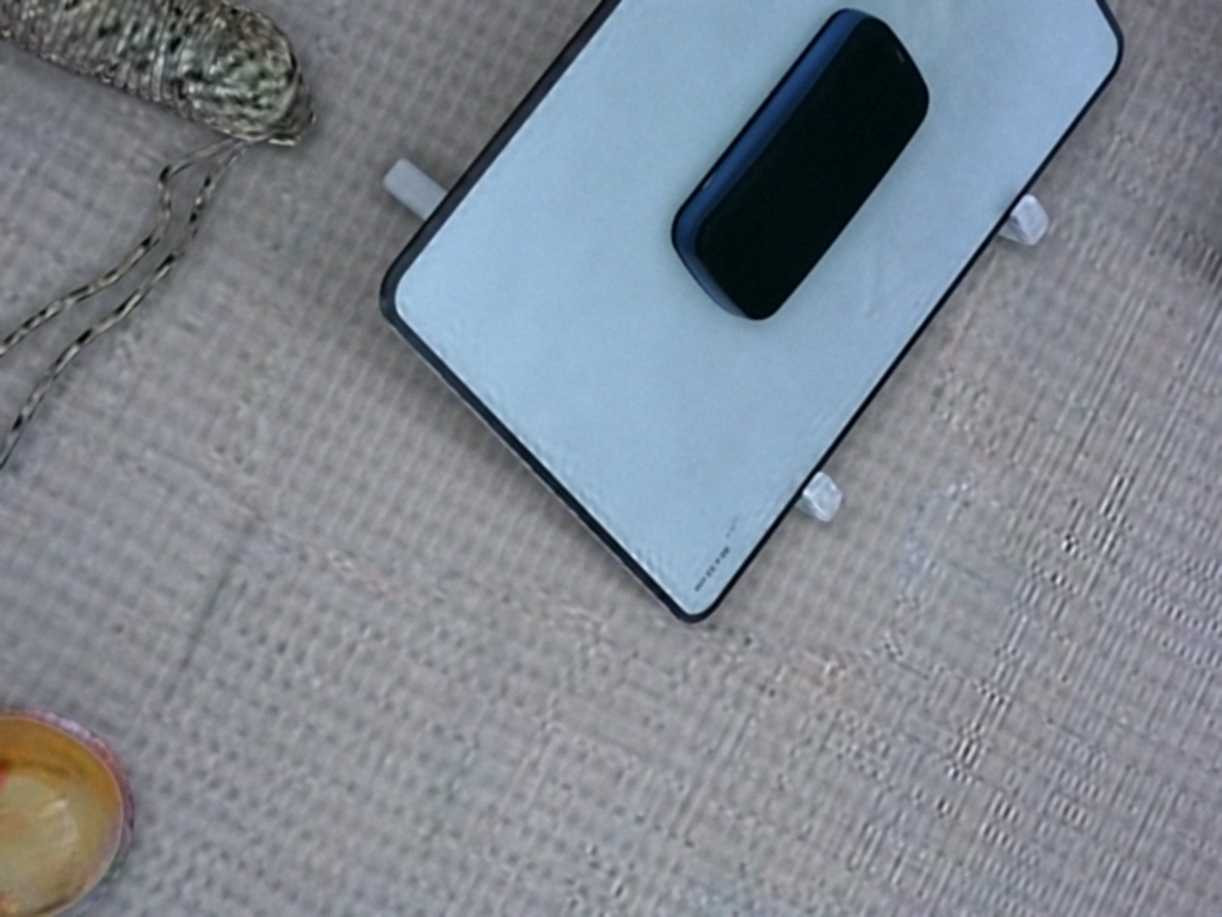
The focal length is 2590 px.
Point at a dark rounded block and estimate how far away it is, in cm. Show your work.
Pixel: (808, 131)
Edges: (704, 291), (900, 41)
Apparent size = √((900 − 704)² + (291 − 41)²) = 318 px
Actual size ≈ 11.5 cm
Distance = focal length × actual size ÷ apparent size = 2590 × 11.5 ÷ 318 = 93.7 cm
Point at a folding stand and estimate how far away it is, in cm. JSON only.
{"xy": [430, 196], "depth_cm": 100.6}
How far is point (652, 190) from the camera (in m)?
0.90
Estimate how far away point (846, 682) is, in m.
1.03
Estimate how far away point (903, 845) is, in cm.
103.1
